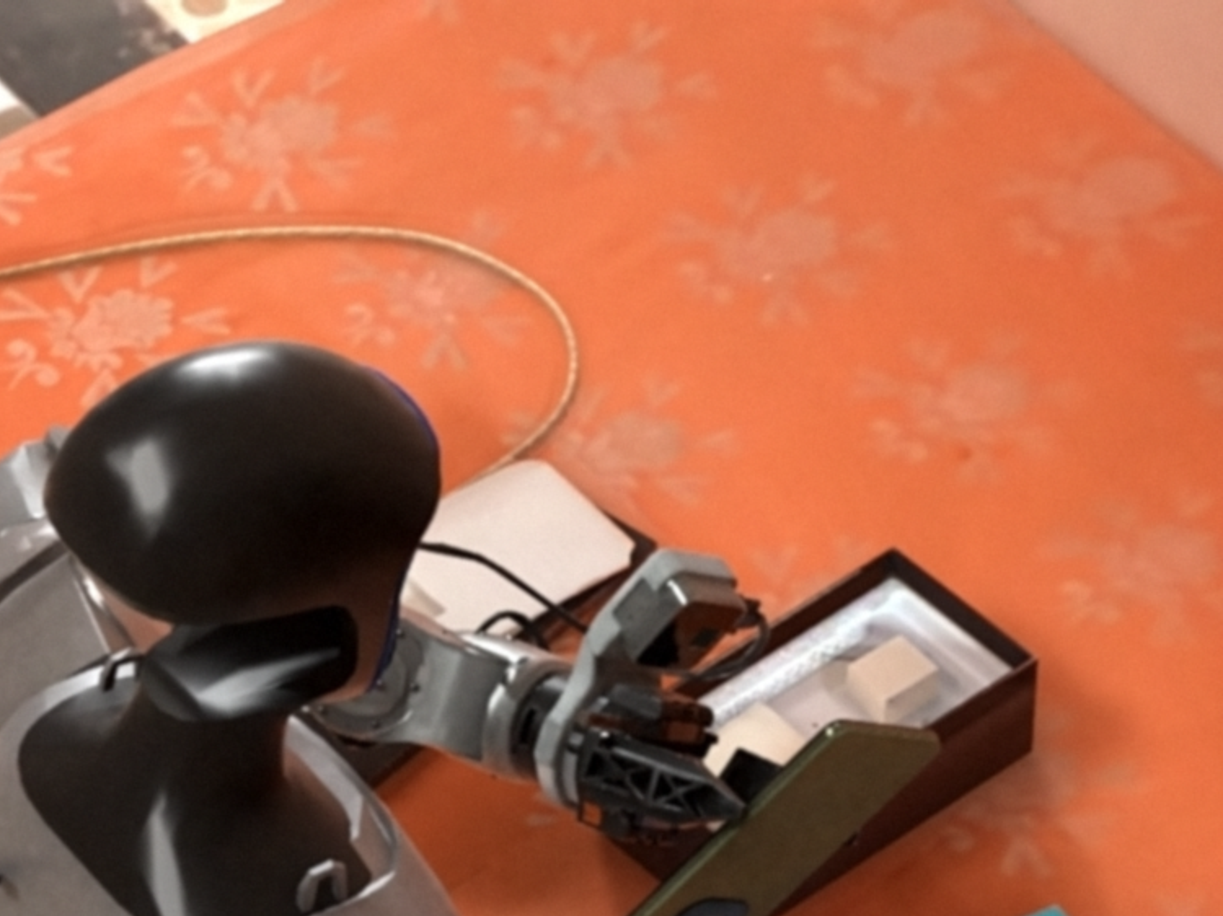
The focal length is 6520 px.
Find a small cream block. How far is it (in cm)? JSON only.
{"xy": [897, 685], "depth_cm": 292.1}
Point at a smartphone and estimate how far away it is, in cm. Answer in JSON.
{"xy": [728, 877], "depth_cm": 269.4}
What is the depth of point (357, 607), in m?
2.38
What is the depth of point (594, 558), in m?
3.01
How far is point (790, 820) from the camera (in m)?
2.68
